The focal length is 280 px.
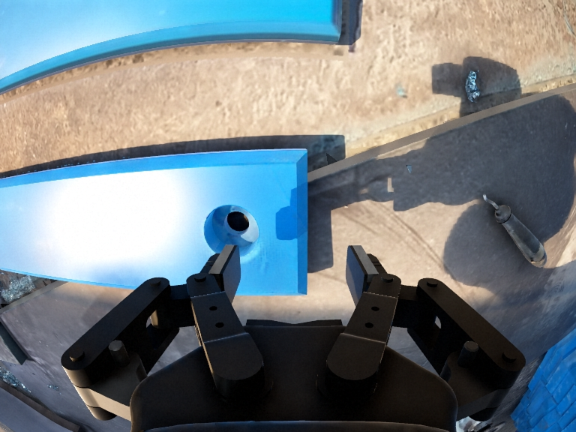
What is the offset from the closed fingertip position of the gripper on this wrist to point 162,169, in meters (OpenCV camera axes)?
(-0.088, -0.058, 0.024)

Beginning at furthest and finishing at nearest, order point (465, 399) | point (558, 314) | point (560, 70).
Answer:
point (558, 314)
point (560, 70)
point (465, 399)

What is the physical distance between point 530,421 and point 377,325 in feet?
2.614

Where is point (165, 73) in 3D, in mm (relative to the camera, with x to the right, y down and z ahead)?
(-101, -118, 198)

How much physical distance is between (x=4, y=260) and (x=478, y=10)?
560mm

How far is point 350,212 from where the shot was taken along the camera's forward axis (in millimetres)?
222

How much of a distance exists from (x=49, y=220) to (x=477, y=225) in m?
0.399

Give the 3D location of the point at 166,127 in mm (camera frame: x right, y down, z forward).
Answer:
(-102, -75, 215)

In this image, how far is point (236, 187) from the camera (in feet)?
0.593

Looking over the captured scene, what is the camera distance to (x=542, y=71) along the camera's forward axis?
192 millimetres

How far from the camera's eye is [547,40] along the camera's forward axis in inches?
7.02

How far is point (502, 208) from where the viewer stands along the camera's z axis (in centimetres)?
21.3

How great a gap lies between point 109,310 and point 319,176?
0.261m

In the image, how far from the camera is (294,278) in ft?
0.651

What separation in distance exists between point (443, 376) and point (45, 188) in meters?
0.291

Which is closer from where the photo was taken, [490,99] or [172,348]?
[490,99]

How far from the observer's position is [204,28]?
0.159 metres

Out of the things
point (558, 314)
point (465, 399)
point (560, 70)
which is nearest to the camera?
point (465, 399)

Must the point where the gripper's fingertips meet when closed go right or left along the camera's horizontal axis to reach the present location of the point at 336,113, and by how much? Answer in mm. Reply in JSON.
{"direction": "right", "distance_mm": 36}

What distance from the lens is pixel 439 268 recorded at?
0.820 feet

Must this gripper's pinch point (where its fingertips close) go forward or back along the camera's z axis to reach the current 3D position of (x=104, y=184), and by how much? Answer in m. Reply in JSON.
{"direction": "forward", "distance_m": 0.027}

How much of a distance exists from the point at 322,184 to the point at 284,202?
0.043m

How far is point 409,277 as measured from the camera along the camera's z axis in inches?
9.90

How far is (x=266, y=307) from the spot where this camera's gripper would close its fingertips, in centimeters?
12.2

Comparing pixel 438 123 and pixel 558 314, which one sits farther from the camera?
pixel 558 314

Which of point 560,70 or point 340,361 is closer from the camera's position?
point 340,361

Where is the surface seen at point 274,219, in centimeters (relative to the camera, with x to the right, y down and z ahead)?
(-0.9, 0.2, 18.6)
